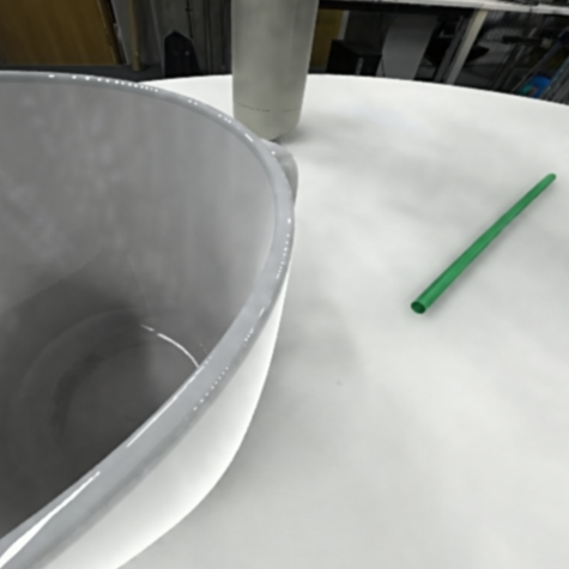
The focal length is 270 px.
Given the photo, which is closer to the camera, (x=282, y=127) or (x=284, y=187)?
(x=284, y=187)

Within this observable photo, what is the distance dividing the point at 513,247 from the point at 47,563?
0.267 m

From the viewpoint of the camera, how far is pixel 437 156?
0.308 metres

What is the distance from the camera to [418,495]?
0.098 metres

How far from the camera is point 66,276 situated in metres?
0.087

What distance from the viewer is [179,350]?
0.111 metres

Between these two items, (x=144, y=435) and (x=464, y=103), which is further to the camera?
(x=464, y=103)

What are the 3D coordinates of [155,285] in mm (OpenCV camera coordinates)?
(-53, 2, 104)

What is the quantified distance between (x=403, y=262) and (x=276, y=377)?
4.59 inches

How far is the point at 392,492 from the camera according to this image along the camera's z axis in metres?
0.097

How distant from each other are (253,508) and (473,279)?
17.8 centimetres

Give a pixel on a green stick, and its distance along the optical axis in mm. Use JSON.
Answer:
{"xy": [459, 268], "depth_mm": 177}

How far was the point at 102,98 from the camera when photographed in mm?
63

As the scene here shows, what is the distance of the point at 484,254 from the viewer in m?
0.203

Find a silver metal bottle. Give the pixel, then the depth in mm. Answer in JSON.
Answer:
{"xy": [277, 62], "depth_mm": 240}

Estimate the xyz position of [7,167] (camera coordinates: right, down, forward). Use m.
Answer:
(-0.070, -0.028, 0.064)

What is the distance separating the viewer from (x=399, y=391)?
12.5 cm

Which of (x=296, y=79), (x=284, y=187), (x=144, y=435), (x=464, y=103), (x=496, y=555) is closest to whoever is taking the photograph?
(x=144, y=435)

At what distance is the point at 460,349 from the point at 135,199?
16.0cm
